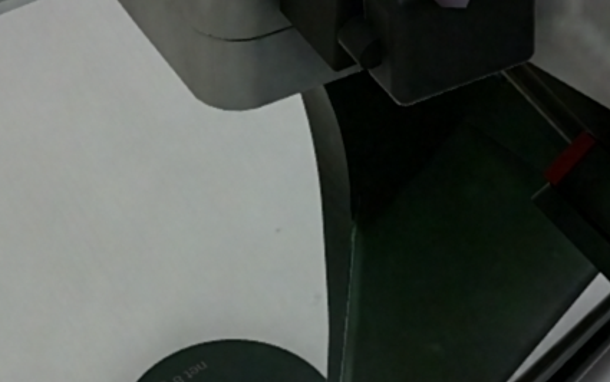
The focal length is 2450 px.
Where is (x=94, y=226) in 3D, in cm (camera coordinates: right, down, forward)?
(-6.3, 1.1, 73.4)

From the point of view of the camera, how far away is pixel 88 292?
718 millimetres

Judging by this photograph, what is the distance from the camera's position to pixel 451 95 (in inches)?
15.15

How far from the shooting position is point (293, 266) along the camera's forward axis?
0.72 meters

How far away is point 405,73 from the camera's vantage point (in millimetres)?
267

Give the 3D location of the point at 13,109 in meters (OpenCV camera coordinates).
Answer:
(-0.091, -0.025, 0.765)

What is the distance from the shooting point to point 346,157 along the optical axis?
38.2 centimetres

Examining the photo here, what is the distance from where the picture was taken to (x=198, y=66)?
0.29 meters

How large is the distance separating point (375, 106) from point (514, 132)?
2.8 cm

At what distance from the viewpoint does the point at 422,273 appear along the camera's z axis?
40.4 centimetres

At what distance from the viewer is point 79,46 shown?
0.78 metres

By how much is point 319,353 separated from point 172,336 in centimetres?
4.3

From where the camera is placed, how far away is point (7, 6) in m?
0.81

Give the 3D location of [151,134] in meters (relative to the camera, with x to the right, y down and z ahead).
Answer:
(-0.047, -0.018, 0.757)
